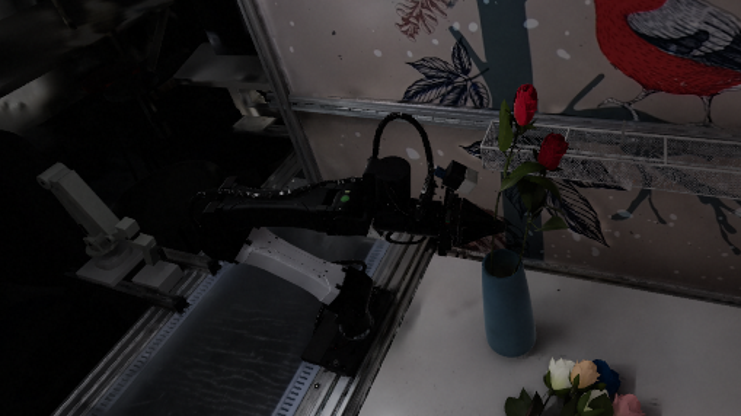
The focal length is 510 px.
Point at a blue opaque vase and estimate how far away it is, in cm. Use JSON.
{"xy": [505, 313], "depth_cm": 88.9}
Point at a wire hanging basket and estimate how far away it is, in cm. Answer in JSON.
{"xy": [664, 140], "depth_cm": 83.4}
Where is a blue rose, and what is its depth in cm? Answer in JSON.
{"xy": [606, 381], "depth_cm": 85.8}
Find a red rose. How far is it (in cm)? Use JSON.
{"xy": [520, 109], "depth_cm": 66.8}
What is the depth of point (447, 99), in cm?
102.3
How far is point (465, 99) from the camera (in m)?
1.007
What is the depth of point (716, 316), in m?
0.959
